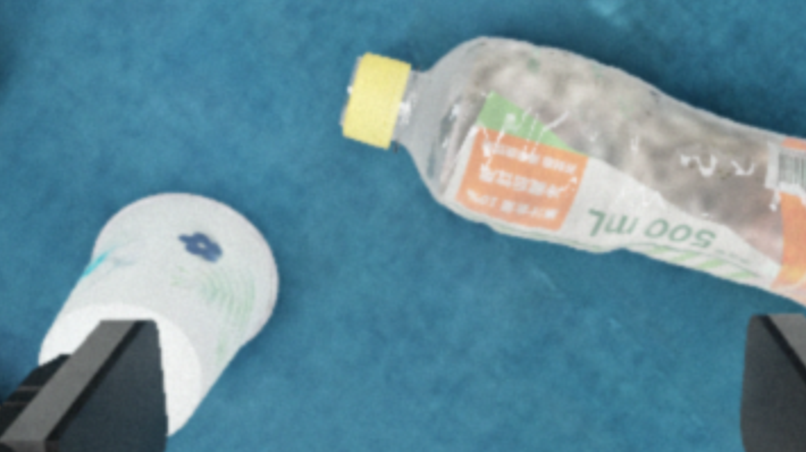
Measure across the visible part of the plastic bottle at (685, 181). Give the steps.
Physical size ≈ 5.4 cm
Edges: (664, 261), (705, 111)
Size in the image = √((705 − 664)² + (261 − 111)²) = 156 px
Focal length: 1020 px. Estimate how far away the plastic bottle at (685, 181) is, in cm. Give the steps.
Depth = focal length × physical size / size in the image = 1020 × 5.4 / 156 = 35.3 cm
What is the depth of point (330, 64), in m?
0.383
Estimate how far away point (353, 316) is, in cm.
41.6
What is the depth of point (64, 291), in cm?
41.2
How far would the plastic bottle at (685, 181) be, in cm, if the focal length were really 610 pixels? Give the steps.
Depth = focal length × physical size / size in the image = 610 × 5.4 / 156 = 21.1 cm
